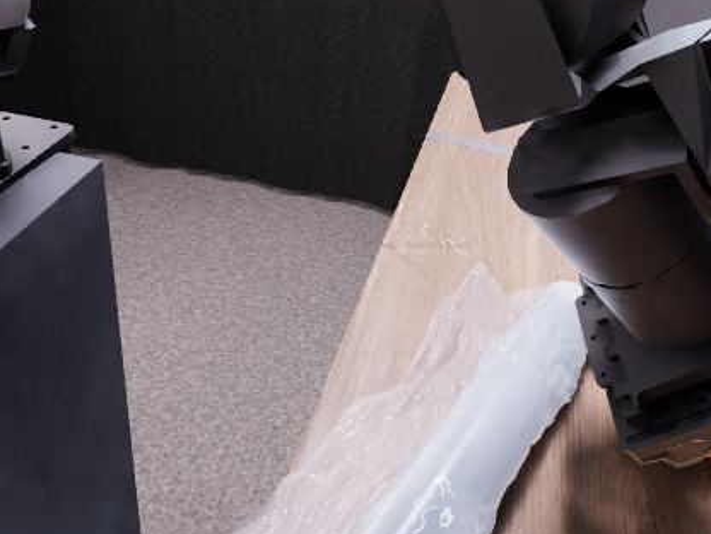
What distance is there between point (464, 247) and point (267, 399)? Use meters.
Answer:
1.19
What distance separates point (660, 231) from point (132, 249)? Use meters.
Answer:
1.97
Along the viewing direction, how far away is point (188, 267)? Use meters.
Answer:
2.03
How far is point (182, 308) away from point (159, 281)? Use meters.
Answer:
0.13
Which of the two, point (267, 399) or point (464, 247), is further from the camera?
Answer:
point (267, 399)
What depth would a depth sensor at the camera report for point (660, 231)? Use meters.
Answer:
0.24
